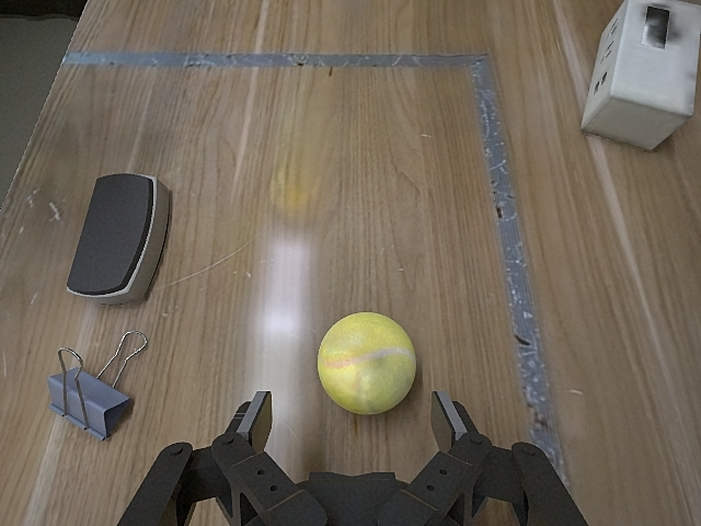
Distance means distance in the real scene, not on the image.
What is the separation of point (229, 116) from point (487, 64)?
0.278 metres

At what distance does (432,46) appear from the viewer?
387mm

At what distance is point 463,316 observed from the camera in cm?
28.3

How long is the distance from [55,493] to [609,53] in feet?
1.929

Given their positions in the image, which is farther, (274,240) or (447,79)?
(447,79)

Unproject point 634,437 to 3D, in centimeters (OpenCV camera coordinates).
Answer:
(20.2, 12.4, 25.0)

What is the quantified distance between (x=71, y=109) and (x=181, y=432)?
347 mm

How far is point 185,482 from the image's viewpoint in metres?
0.133

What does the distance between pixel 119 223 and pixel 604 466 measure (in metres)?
0.406

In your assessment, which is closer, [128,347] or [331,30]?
[128,347]

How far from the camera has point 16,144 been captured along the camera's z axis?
143.7 cm

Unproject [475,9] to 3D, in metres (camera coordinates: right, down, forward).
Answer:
(0.145, -0.292, 0.406)

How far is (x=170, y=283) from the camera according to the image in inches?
11.71

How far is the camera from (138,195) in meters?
0.297

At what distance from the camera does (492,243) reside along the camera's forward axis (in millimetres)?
304

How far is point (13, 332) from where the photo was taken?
28.5 cm

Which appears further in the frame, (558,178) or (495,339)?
(558,178)
